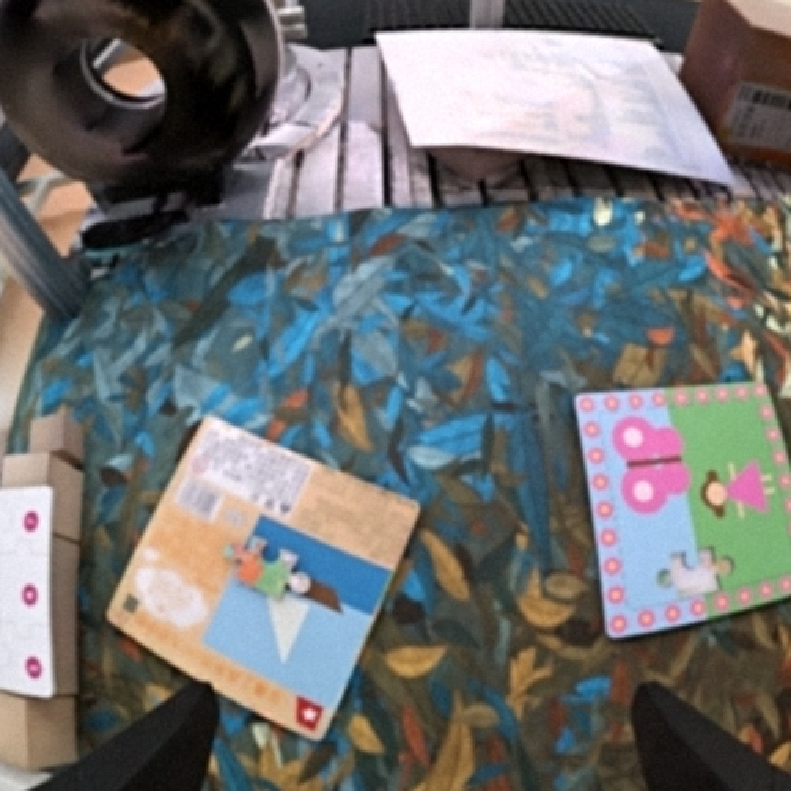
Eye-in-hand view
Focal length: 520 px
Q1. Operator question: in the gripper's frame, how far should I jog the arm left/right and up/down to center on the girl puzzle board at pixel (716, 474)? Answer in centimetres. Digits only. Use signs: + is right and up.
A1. (18.0, -3.8)

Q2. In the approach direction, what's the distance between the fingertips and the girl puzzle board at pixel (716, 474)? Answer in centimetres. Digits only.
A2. 19.3

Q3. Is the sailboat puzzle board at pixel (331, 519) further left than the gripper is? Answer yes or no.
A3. yes

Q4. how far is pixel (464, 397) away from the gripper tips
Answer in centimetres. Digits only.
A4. 23.9

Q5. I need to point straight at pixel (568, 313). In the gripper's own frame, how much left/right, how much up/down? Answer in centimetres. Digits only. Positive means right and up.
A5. (9.8, 5.1)

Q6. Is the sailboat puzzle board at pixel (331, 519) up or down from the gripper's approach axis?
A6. down

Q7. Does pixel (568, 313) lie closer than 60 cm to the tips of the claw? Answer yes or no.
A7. yes

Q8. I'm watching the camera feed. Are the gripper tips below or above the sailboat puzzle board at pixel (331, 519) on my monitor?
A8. below

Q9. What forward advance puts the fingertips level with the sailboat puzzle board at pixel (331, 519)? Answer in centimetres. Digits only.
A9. 18.4

